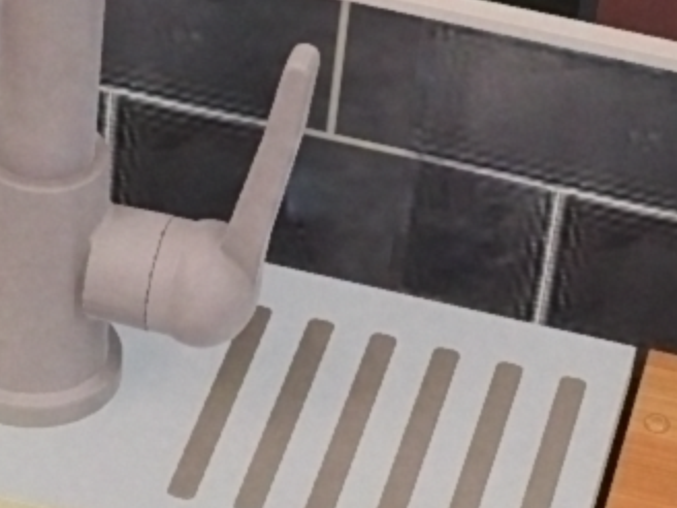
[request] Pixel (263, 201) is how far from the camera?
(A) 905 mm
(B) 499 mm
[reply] A
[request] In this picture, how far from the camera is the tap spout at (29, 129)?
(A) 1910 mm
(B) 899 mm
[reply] B
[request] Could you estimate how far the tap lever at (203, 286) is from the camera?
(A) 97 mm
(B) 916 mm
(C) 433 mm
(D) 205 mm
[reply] B
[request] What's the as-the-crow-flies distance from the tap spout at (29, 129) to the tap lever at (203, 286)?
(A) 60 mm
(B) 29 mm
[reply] A
